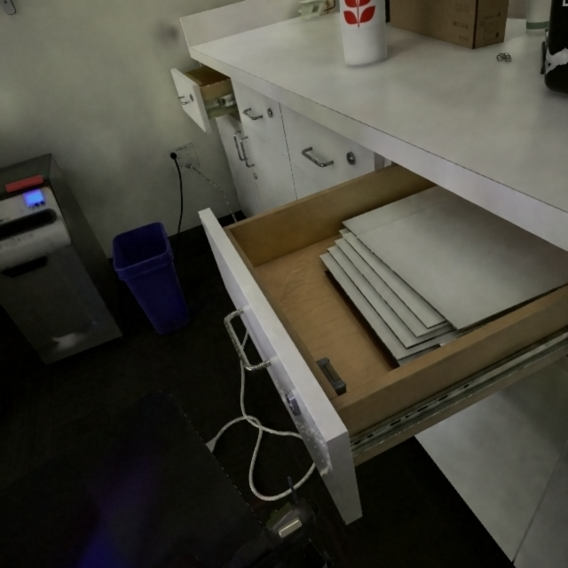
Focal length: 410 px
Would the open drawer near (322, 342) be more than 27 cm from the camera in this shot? Yep.
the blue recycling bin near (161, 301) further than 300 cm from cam Nope.
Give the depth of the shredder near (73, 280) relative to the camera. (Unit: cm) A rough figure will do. Approximately 142 cm.
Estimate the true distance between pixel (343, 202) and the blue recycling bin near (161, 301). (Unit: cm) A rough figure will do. Approximately 104 cm.
